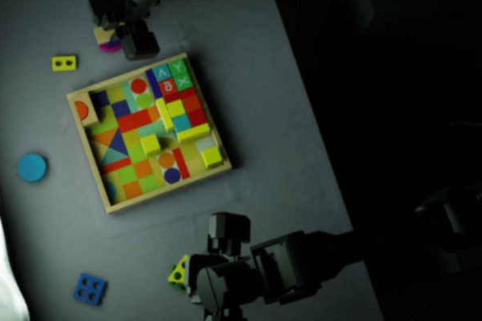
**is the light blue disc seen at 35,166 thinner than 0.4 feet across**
yes

